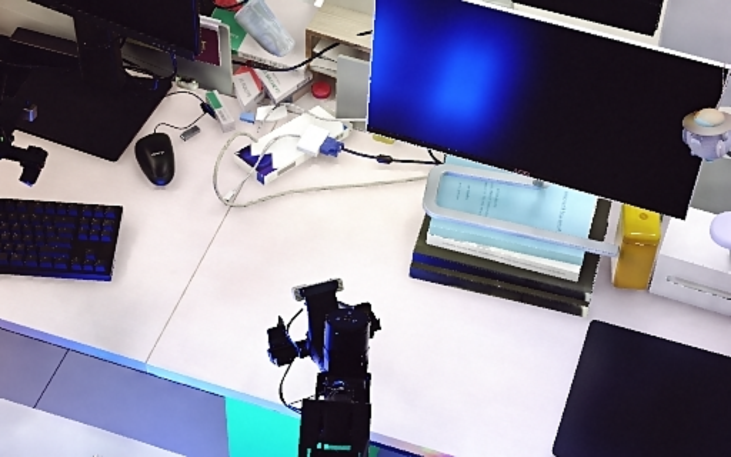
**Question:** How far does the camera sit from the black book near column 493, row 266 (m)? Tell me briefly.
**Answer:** Roughly 2.45 m.

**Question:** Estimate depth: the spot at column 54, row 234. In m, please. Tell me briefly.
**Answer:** 2.48 m or so.

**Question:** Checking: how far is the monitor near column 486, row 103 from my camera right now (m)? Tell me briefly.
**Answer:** I'd estimate 2.32 m.

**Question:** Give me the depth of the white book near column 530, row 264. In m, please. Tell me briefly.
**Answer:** The camera is 2.43 m from the white book near column 530, row 264.

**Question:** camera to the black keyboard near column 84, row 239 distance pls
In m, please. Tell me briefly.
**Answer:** Approximately 2.48 m.

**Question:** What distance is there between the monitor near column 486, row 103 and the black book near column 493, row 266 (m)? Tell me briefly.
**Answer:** Close to 0.28 m.

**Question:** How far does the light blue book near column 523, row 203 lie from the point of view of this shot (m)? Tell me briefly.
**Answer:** Approximately 2.47 m.

